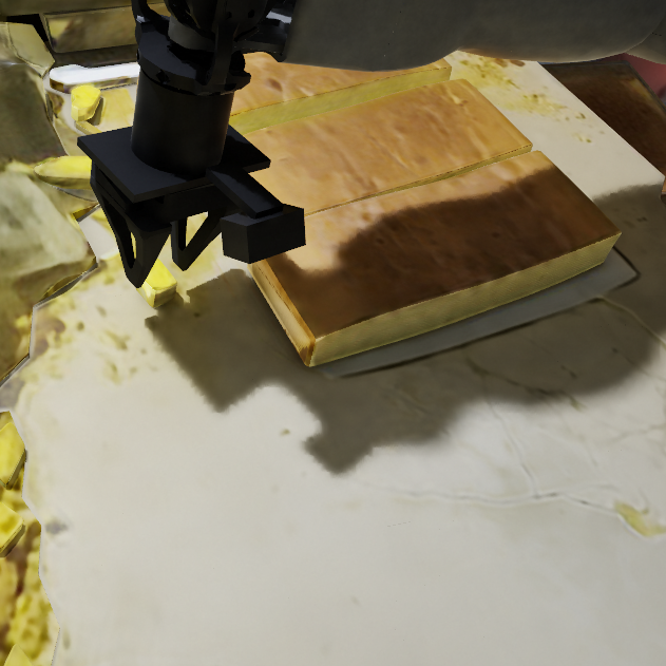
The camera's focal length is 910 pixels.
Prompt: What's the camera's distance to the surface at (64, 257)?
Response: Maybe 25 inches.

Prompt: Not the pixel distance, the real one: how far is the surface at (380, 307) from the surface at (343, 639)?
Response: I get 9 inches.

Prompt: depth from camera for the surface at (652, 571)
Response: It's about 22 inches away.

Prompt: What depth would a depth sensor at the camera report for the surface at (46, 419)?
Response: Roughly 22 inches.

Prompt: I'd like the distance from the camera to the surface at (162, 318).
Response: I'd say 25 inches.

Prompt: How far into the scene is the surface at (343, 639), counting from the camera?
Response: Close to 20 inches.

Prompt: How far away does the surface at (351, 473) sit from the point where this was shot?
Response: About 23 inches.

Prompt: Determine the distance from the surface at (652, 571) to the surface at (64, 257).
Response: About 17 inches apart.

